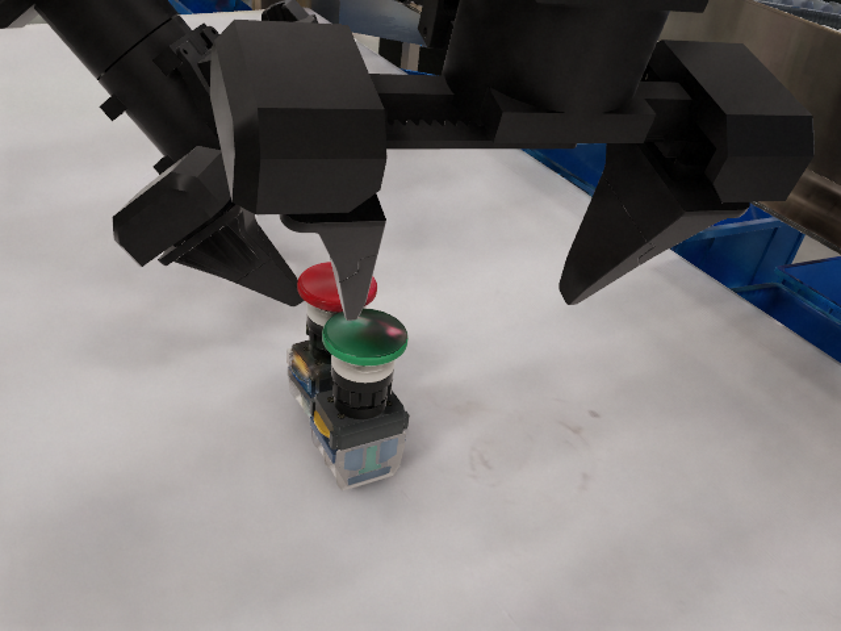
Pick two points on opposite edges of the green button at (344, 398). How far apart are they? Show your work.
True size ≈ 4.2 cm
Endpoints: (310, 399), (397, 398)
Size in pixels = √((397 − 310)² + (399 − 398)²) = 87 px
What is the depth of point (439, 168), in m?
0.729
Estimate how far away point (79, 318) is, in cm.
50.9
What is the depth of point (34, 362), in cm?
47.3
